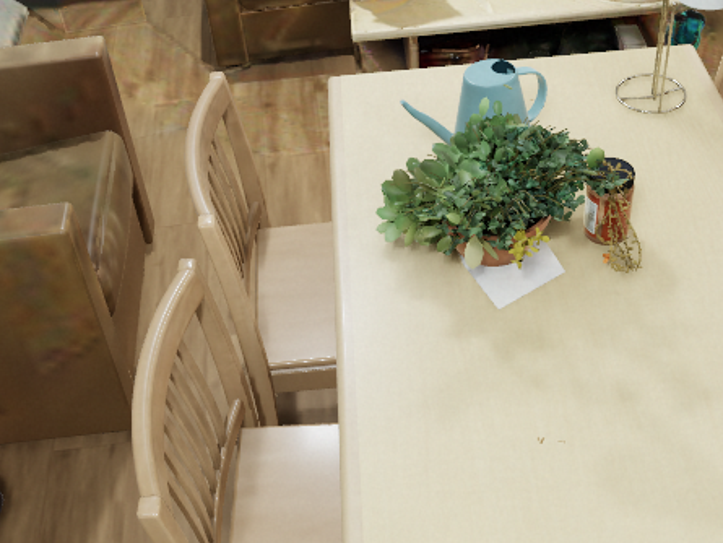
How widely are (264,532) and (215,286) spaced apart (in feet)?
3.743

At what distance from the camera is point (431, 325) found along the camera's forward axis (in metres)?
1.611

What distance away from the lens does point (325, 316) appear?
2.046 m

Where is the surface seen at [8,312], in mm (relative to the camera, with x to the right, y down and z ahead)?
(-734, 85, 2093)

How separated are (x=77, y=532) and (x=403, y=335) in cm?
105.3

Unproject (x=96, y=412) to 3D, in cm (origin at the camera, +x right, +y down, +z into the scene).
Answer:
(-61.1, 32.2, 233.9)

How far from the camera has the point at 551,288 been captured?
1.650m

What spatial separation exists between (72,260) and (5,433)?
58.7 centimetres

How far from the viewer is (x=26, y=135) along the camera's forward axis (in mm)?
2560

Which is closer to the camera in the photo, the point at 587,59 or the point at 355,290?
the point at 355,290

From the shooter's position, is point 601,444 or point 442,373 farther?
point 442,373

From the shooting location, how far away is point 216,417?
169.6cm

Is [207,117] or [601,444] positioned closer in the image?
[601,444]

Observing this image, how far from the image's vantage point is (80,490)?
7.610 ft

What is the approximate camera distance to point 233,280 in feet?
5.752

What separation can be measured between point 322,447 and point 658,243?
0.675 meters

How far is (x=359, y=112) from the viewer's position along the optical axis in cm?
203.1
